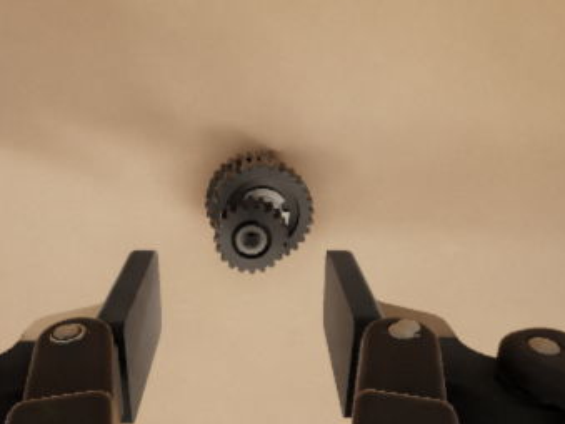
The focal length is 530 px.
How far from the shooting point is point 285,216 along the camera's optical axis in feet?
0.546

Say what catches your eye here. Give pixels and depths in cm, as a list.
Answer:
- small black gear (272,237): 15.8 cm

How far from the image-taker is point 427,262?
0.198 metres

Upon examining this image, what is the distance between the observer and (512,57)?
17.9cm

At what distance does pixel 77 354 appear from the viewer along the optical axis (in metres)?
0.077

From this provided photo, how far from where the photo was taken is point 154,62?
0.562ft

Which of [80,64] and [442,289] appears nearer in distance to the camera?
[80,64]

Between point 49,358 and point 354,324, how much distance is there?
50 millimetres

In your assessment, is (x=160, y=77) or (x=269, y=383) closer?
(x=160, y=77)

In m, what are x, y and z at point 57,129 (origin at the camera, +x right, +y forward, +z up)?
(-0.075, 0.175, 0.028)

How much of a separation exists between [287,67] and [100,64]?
6.0 centimetres

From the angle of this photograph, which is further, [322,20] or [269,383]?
[269,383]

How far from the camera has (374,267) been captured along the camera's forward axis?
7.78 inches

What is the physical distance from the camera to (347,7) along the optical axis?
17.1 cm

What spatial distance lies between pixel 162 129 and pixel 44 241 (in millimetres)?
60

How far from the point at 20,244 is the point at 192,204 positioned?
0.209ft

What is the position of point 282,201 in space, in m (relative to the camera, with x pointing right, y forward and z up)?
(0.000, 0.165, 0.003)

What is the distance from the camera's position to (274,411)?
0.700 ft
